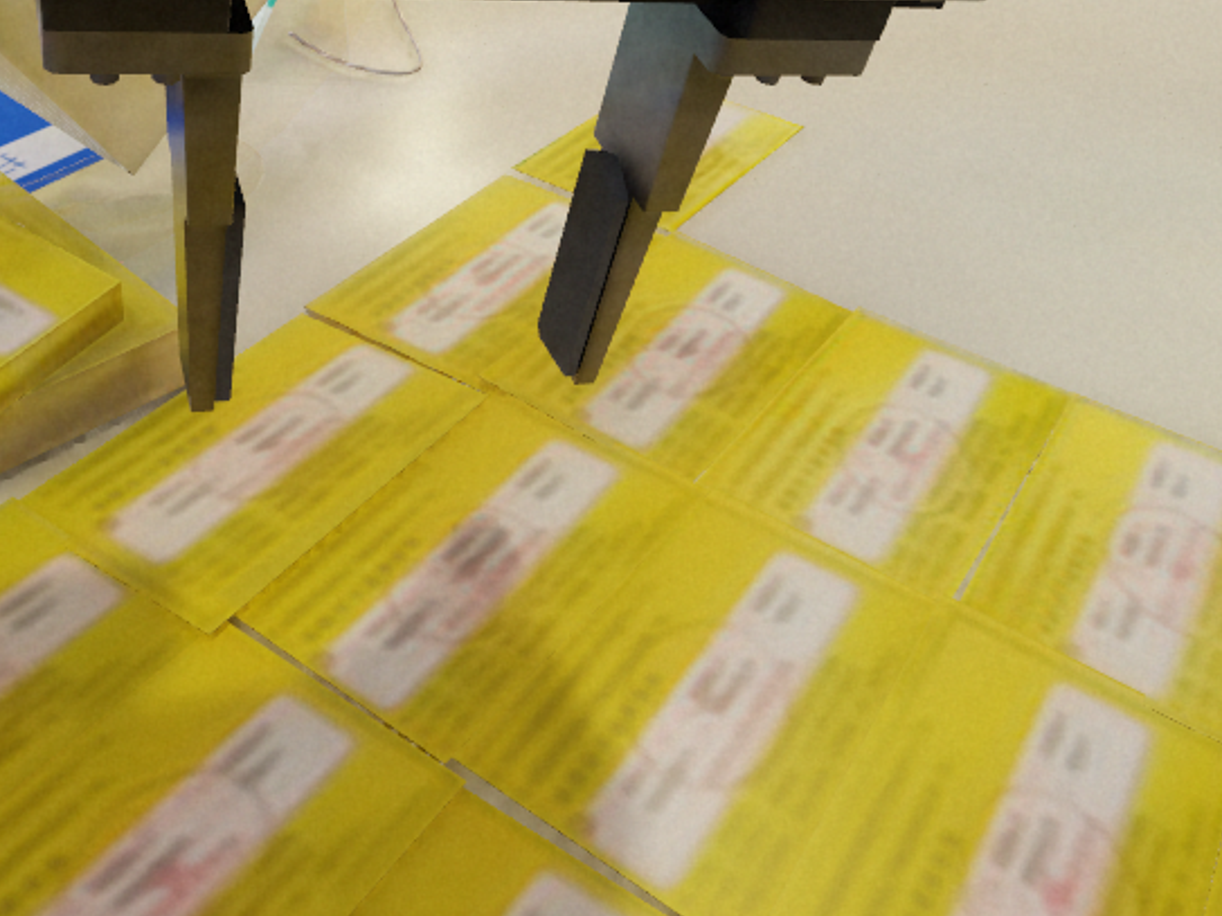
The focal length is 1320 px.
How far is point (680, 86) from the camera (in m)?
0.205
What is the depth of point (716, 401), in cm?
30.3
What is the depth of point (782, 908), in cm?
19.9
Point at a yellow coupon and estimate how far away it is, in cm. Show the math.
Pixel: (743, 757)
Edge pixels: (574, 631), (843, 777)
Size in the image = sqrt((843 - 574)^2 + (777 - 631)^2) = 306 px
Real size ≈ 5.2 cm
Depth = focal length * real size / size in the image = 1320 * 5.2 / 306 = 22.4 cm
